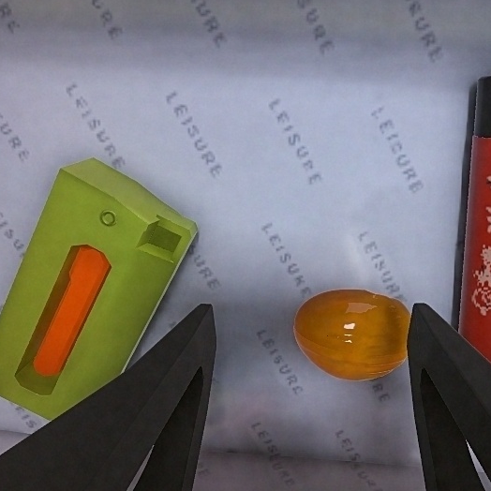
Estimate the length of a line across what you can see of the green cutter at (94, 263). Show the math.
Real size ≈ 7.2 cm
Endpoints: (20, 405), (137, 182)
Size in the image = √((137 − 20)² + (405 − 182)²) = 252 px
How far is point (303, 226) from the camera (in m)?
0.132
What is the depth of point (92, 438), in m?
0.064
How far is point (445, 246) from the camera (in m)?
0.132
